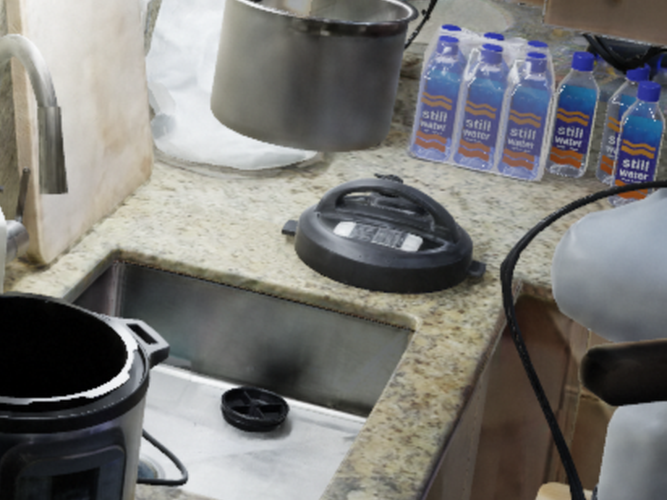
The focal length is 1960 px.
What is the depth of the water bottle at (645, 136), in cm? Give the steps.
True size ≈ 5.6 cm
Opposite edges: (620, 132), (661, 139)
Apparent size = √((661 − 620)² + (139 − 132)²) = 42 px
Distance = focal length × true size / apparent size = 1960 × 5.6 / 42 = 261.3 cm
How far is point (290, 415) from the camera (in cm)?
239.4
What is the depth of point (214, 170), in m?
2.743
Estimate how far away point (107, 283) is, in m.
2.458
